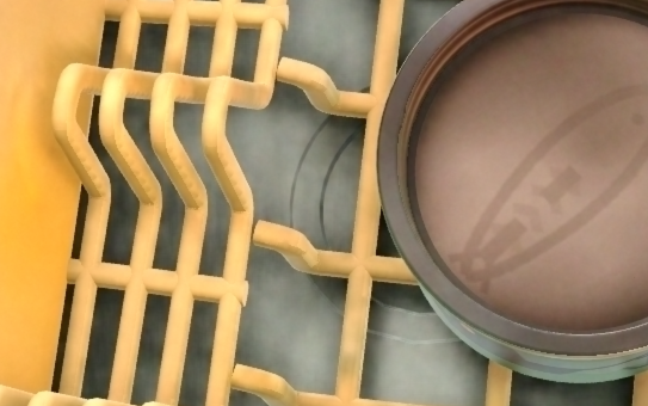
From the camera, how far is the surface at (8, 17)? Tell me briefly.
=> 15.0 inches.
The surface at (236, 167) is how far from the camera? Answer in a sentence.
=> I'd estimate 15.3 inches.
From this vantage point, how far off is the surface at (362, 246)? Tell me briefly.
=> Looks like 16.1 inches.
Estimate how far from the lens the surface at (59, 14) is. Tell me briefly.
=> Around 15.6 inches.
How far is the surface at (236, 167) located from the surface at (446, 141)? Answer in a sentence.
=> I get 1.4 inches.
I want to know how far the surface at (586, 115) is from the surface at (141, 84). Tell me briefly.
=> roughly 2.9 inches
